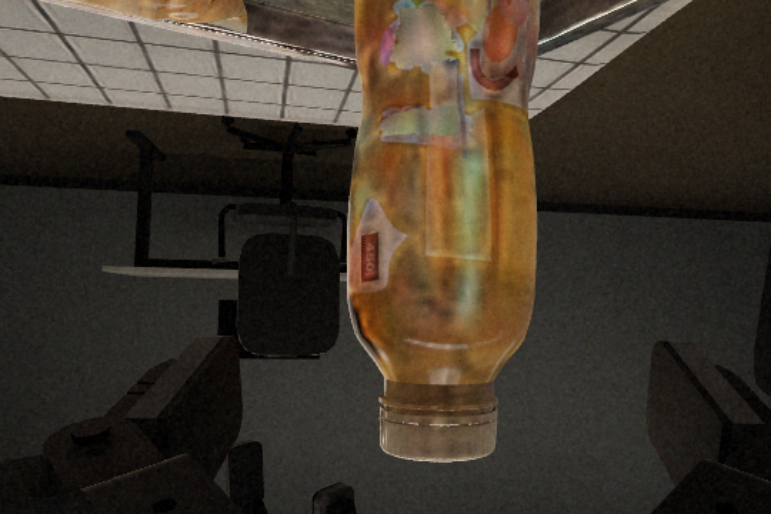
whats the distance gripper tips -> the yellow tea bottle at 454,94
9.8 centimeters
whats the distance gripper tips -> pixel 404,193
7.6 centimeters
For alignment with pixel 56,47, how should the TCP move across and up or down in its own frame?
21.0 centimeters left, 7.1 centimeters up
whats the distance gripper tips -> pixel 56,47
34.1 centimeters
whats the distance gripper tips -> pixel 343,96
33.9 centimeters
